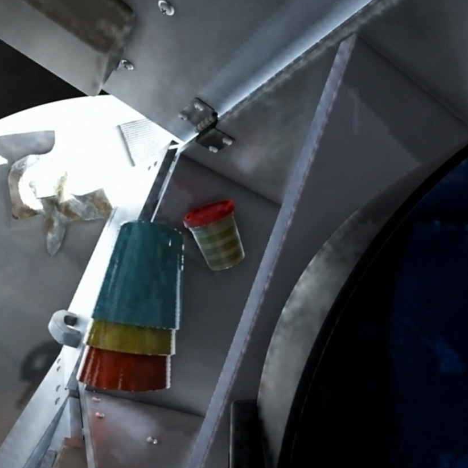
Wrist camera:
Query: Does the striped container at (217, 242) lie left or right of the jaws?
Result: Confirmed: left.
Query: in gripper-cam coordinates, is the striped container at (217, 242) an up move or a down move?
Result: Shift up, then it points at the striped container at (217, 242).
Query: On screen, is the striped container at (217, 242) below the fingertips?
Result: No.
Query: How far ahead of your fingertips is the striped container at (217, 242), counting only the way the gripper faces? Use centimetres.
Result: Roughly 25.1 centimeters ahead of the tips.
